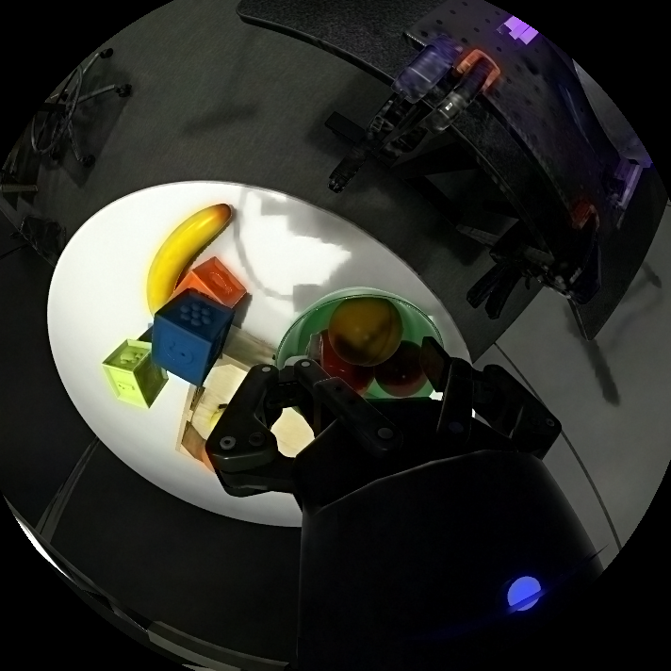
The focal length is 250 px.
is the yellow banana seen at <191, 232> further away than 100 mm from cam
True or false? true
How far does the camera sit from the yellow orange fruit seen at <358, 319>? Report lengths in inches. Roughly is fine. 7 in
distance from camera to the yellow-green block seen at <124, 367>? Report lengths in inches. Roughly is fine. 8 in
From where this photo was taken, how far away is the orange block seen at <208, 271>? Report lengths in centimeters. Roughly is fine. 22 cm
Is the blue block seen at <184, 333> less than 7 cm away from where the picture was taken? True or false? false
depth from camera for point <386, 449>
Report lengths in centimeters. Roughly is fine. 7 cm
